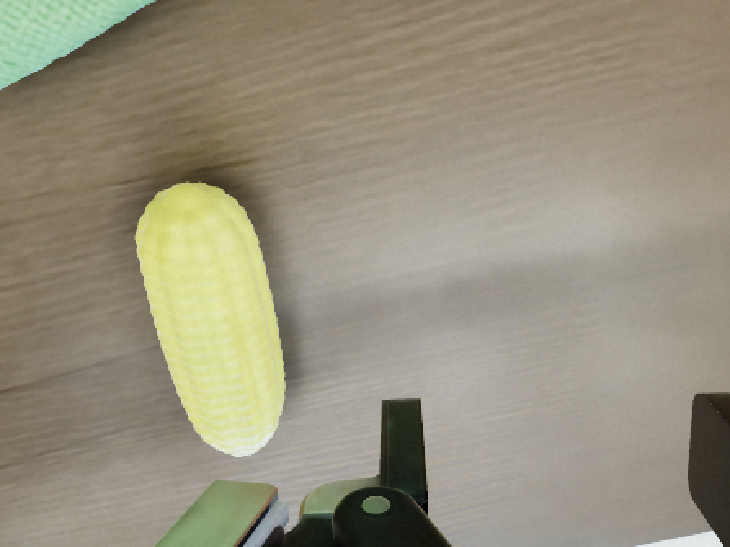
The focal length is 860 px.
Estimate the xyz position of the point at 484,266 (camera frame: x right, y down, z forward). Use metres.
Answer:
(0.036, -0.002, 0.257)

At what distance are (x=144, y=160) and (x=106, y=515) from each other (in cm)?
15.0

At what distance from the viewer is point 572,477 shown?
1.048 feet

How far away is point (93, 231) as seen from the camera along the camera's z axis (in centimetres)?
24.1

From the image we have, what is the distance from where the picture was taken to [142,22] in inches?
8.15

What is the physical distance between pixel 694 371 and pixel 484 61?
0.139 meters

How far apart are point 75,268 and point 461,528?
0.587ft

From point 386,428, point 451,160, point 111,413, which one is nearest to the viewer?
point 386,428

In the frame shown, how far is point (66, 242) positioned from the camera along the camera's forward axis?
24.3cm

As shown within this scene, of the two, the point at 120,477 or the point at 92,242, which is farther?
the point at 120,477

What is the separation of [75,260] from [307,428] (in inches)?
3.82

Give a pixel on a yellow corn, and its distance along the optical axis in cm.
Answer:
[188, 293], 21.6 cm

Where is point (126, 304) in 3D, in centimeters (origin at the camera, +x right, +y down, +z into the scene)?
(-7.1, 0.9, 25.7)

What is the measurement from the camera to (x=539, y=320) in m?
0.272

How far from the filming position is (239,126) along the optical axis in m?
0.225

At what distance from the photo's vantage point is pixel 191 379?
237mm

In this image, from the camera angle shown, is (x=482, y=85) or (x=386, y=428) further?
(x=482, y=85)

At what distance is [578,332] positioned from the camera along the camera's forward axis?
27.6 cm
